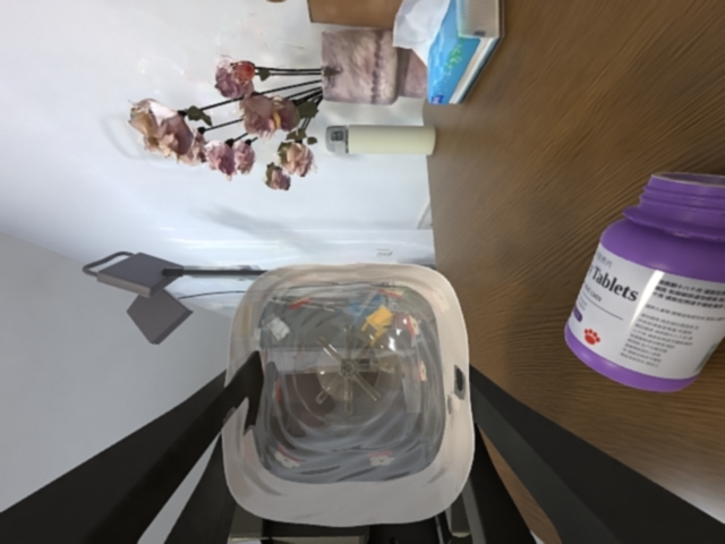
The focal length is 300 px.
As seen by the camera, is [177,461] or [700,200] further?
[700,200]

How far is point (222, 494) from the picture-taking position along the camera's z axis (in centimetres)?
7.9

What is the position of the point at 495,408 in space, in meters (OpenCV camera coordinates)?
(0.030, 0.031, 0.069)

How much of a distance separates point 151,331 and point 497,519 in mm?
1249

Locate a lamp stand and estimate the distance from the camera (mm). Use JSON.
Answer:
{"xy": [159, 312], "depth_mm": 1070}

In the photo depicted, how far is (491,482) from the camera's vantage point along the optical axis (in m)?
0.083

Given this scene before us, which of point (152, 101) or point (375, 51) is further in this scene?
point (375, 51)

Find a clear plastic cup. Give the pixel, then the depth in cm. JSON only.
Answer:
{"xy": [402, 438], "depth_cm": 12.6}

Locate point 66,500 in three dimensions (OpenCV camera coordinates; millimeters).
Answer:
(-43, 33, 44)

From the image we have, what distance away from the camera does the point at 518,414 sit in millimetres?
66

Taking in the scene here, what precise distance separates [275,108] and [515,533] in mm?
664

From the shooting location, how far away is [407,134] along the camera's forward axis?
2.169 feet

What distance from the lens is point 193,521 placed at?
0.247 ft

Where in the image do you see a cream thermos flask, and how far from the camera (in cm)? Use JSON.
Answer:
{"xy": [369, 145], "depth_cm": 66.8}

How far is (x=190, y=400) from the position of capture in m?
0.070

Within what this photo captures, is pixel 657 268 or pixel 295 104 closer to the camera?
pixel 657 268

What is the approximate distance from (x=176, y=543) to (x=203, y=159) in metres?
0.672

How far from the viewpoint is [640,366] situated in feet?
0.477

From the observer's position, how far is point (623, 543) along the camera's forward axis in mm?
39

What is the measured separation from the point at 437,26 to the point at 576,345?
0.447m
